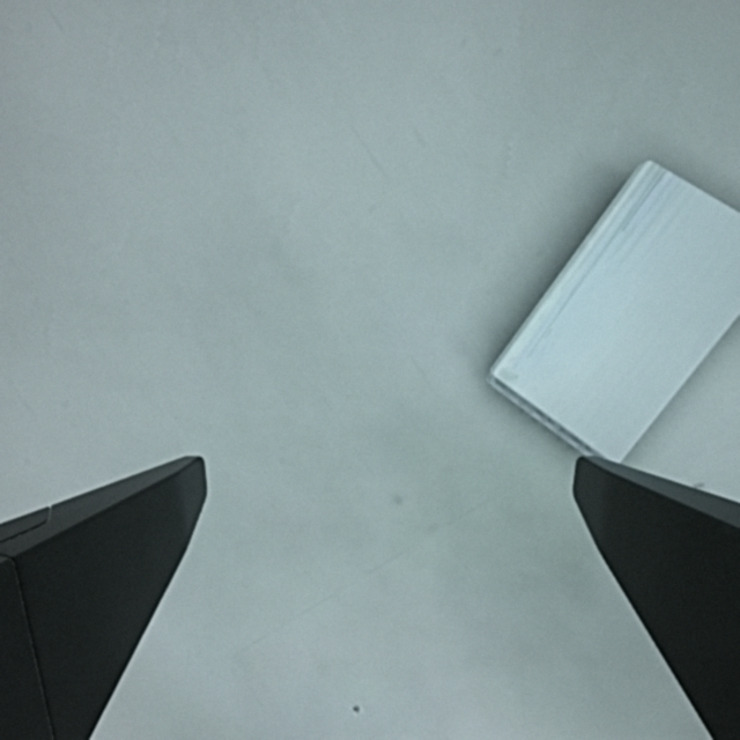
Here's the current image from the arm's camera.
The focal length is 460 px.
Straight-line range from the fingertips to the point at (638,202): 136 millimetres.
To center the point at (118,104) on the tool axis, the gripper moves 115 millimetres to the left and 114 millimetres up.
The point at (701,27) is located 202 millimetres from the end effector's fingertips.
